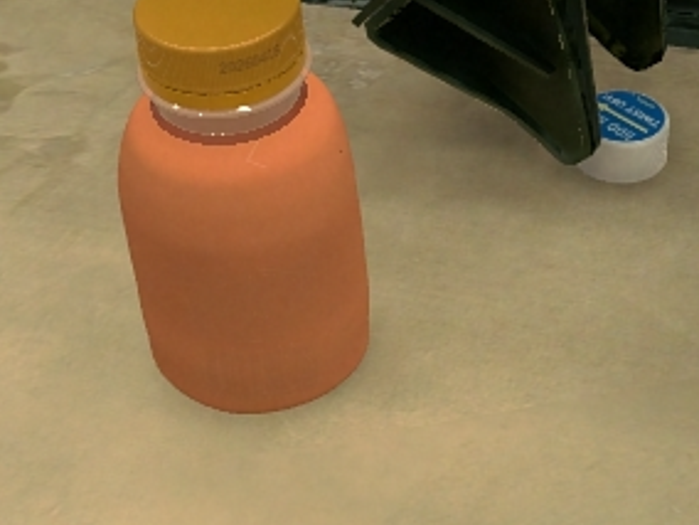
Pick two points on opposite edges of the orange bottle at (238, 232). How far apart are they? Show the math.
Physical size ≈ 6.0 cm
Endpoints: (128, 247), (361, 216)
Size in the image = √((361 - 128)² + (247 - 216)²) = 235 px
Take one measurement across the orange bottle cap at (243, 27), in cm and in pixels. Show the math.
Physical size ≈ 3.9 cm
Endpoints: (132, 27), (304, 27)
Size in the image = 304 - 132 = 172 px
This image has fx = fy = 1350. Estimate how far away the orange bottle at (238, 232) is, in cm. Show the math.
Distance from the camera = focal length × physical size / size in the image = 1350 × 6.0 / 235 = 34.5 cm
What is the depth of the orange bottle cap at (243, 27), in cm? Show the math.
Distance from the camera = focal length × physical size / size in the image = 1350 × 3.9 / 172 = 30.6 cm
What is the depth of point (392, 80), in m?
0.478
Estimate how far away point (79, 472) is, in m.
0.359
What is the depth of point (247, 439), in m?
0.362
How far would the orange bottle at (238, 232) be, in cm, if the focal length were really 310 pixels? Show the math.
Distance from the camera = focal length × physical size / size in the image = 310 × 6.0 / 235 = 7.9 cm
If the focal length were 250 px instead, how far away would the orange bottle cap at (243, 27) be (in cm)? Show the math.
Distance from the camera = focal length × physical size / size in the image = 250 × 3.9 / 172 = 5.7 cm
